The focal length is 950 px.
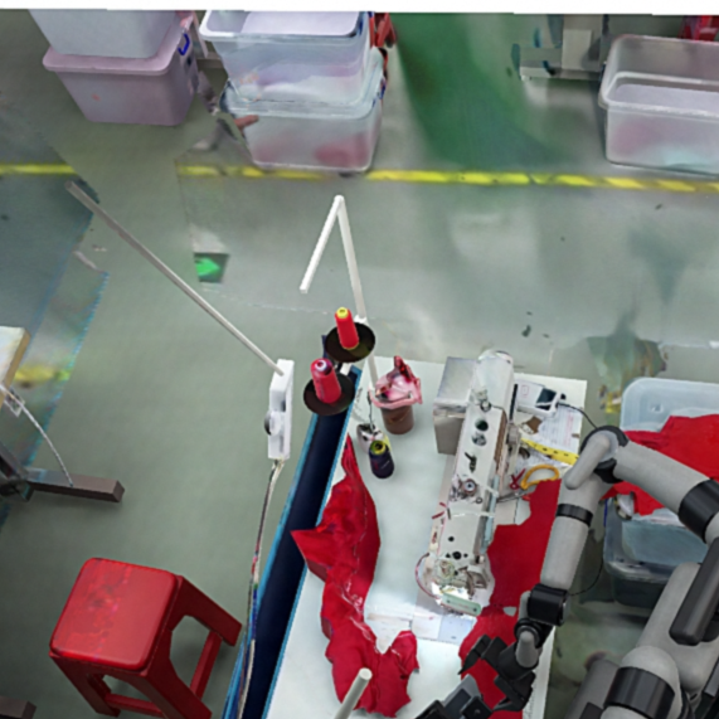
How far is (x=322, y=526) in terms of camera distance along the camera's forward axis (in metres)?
2.084

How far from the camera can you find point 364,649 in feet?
6.220

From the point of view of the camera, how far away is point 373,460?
2129 millimetres

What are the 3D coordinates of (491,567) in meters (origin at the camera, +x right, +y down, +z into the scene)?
(0.284, 0.447, 2.005)

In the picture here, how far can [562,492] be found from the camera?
63.96 inches

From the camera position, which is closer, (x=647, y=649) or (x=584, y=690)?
(x=647, y=649)

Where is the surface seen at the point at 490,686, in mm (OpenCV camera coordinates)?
(263, 659, 1861)

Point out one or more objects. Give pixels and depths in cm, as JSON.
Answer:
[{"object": "white sewing machine", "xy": [450, 557], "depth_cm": 182.1}]

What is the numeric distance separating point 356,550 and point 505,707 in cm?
51.4

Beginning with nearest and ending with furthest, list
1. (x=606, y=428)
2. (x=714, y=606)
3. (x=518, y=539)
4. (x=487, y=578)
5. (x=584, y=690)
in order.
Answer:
(x=714, y=606) → (x=606, y=428) → (x=487, y=578) → (x=518, y=539) → (x=584, y=690)

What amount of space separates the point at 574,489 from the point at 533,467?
535 millimetres

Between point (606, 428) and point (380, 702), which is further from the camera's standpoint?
point (380, 702)

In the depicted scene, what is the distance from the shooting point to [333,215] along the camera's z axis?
5.977 feet

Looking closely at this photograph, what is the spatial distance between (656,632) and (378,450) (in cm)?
83.5

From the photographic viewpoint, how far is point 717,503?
1426 millimetres

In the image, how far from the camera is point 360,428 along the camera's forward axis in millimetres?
2192

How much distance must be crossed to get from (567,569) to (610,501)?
41.27 inches

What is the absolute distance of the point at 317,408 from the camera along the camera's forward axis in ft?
6.591
